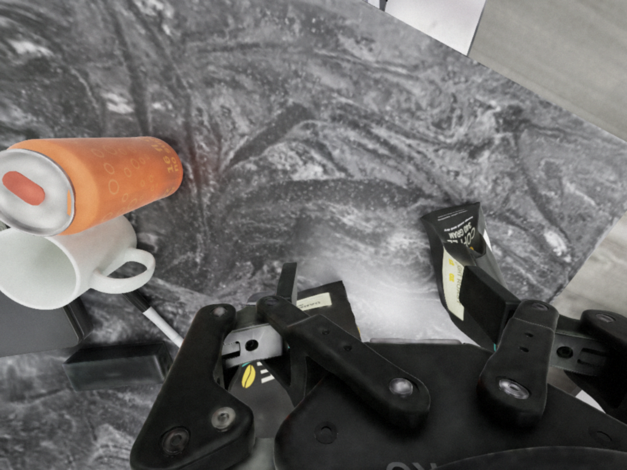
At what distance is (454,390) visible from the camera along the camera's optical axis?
75mm

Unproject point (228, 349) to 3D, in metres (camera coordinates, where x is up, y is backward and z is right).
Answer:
(-0.041, -0.105, -0.031)

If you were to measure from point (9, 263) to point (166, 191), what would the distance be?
0.515 feet

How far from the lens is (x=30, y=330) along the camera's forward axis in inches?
14.15

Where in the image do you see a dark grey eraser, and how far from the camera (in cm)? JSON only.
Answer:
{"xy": [80, 374], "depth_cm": 38.1}

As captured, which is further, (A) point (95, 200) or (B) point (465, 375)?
(A) point (95, 200)

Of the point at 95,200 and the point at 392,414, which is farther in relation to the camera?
the point at 95,200

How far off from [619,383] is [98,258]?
0.37m

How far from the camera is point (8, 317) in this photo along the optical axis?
1.159ft

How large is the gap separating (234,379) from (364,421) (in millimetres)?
57

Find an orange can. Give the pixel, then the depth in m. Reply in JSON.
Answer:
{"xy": [66, 175], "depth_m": 0.175}

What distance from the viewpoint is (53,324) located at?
357 millimetres

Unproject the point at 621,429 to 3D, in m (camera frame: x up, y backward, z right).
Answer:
(-0.044, -0.065, 0.069)

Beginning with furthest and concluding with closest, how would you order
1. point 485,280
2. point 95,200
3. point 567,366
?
point 95,200
point 485,280
point 567,366

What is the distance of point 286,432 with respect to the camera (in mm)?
64

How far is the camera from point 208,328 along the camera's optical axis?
3.71 inches

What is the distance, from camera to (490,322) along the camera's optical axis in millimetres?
127

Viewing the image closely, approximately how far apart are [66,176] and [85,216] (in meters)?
0.03

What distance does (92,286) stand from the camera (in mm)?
279
